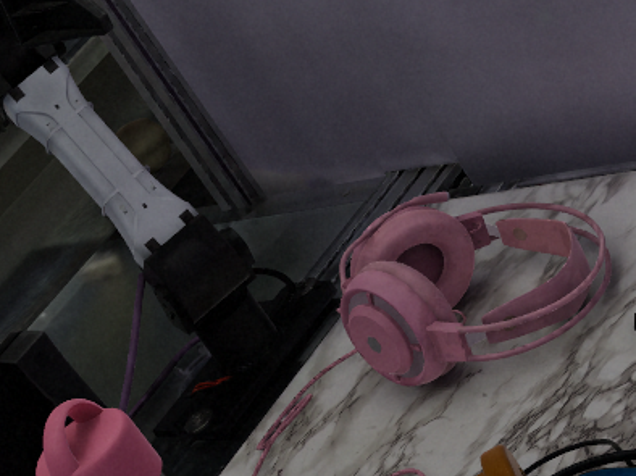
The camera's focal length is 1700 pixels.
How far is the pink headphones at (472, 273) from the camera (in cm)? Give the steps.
Physical span ≈ 22.1 cm
Edge pixels: (340, 315), (603, 233)
Apparent span = √((603 - 340)² + (315 - 233)²) = 275 px
Distance = focal length × physical span / apparent span = 1700 × 22.1 / 275 = 136.6 cm
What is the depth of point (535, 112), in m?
1.54
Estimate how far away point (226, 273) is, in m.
1.48
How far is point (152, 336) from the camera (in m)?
1.78
